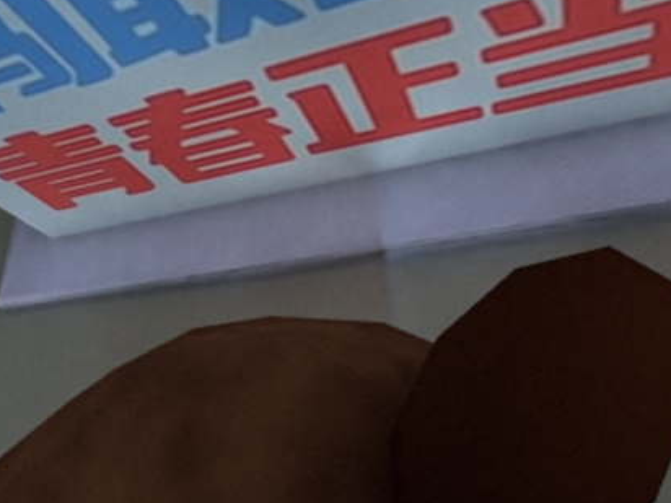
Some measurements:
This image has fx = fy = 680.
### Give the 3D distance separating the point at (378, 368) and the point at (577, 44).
21.2 cm.

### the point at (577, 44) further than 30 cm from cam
No.

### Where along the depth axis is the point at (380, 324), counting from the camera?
7.7 cm.

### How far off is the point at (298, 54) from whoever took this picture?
24.2 cm.

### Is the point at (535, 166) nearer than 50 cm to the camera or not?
Yes.

